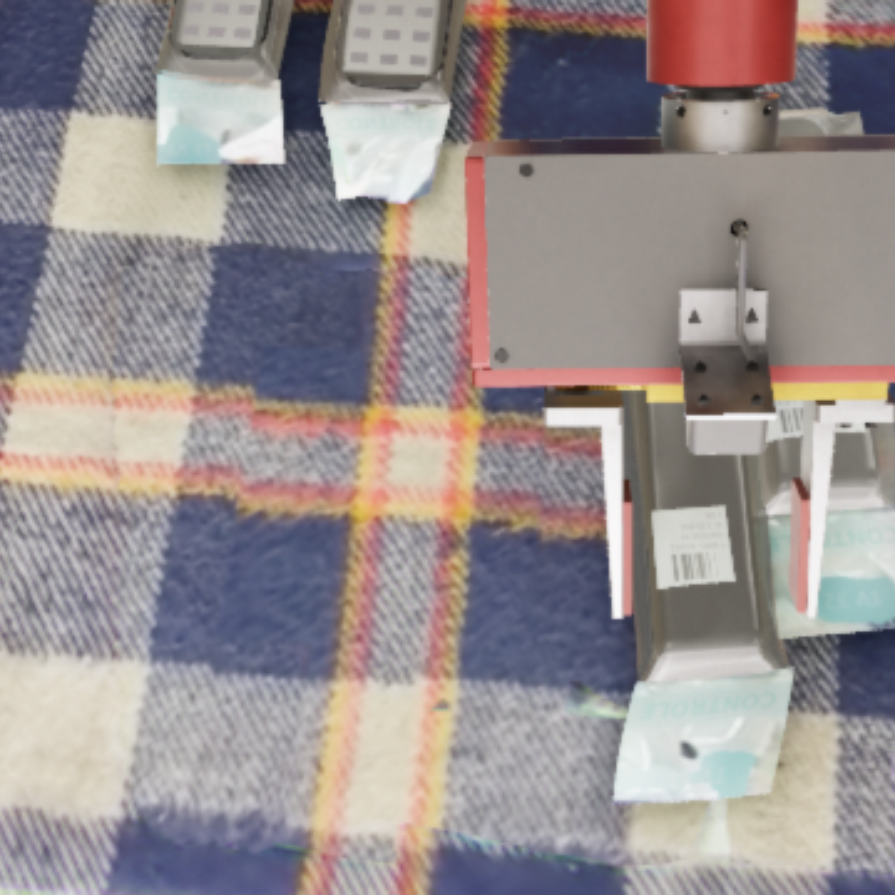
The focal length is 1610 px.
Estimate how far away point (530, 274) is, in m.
0.505
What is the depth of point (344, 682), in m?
0.588
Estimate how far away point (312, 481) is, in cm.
61.8
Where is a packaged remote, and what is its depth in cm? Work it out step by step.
Location: (212, 113)
Opposite edges: (156, 82), (280, 82)
Apparent size = 280 - 156 = 124 px
Actual size ≈ 5.2 cm
Distance = focal length × actual size / apparent size = 1610 × 5.2 / 124 = 67.5 cm
